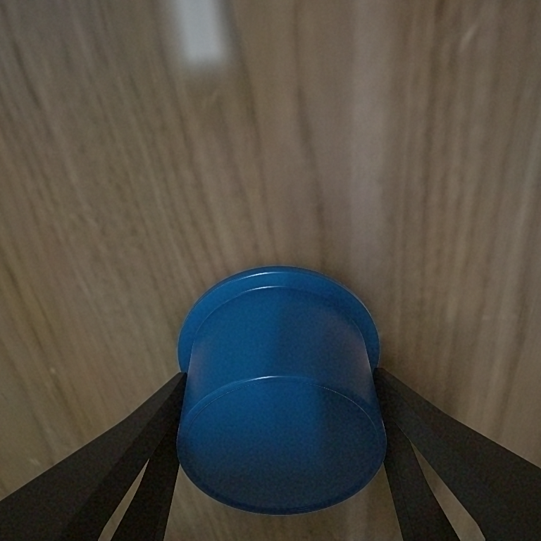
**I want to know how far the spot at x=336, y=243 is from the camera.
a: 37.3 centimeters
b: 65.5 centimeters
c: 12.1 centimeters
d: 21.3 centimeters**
c

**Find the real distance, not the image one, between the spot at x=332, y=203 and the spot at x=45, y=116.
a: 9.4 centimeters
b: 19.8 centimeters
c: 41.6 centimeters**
a

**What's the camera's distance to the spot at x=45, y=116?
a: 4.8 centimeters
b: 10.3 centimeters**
b

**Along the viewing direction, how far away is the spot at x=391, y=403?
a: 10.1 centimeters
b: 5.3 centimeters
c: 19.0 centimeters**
a

